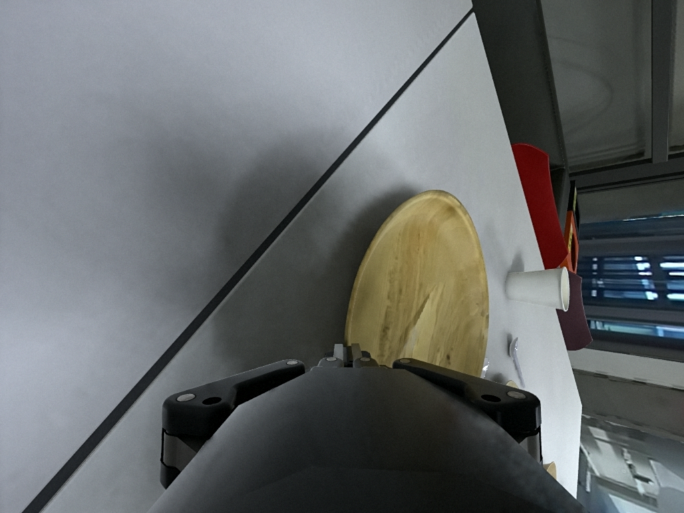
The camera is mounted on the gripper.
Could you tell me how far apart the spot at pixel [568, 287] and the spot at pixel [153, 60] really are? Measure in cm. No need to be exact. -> 66cm
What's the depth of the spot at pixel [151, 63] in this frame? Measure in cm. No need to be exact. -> 15cm
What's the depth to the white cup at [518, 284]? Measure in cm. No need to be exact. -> 53cm
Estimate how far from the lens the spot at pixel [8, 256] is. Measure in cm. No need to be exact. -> 11cm
